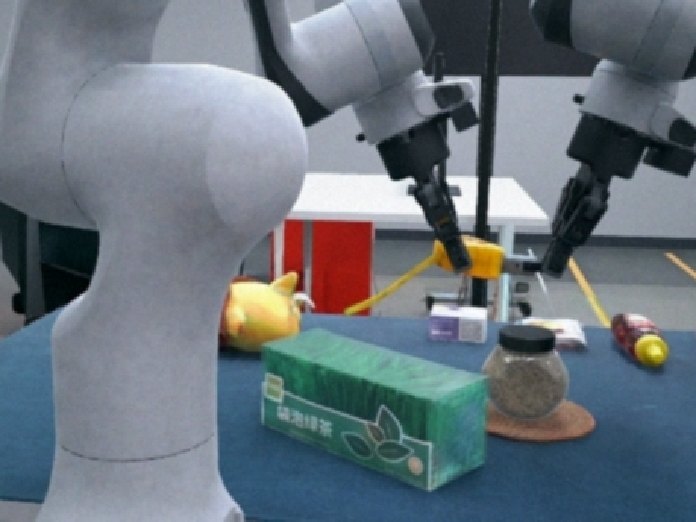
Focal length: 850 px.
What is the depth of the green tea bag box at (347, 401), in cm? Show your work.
Actual size ~ 25.5 cm
Opposite edges: (262, 377), (486, 441)
Size in pixels = sqrt((486 - 262)**2 + (441 - 377)**2) = 233 px
Distance = focal length * actual size / size in pixels = 850 * 25.5 / 233 = 93.0 cm
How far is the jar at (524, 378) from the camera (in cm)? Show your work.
Actual size ~ 7.5 cm
Opposite edges: (521, 418), (526, 353)
Size in pixels = sqrt((526 - 521)**2 + (418 - 353)**2) = 65 px
Distance = focal length * actual size / size in pixels = 850 * 7.5 / 65 = 98.1 cm
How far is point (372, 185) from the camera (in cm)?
291.2
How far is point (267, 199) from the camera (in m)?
0.482
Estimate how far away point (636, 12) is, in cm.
77.4
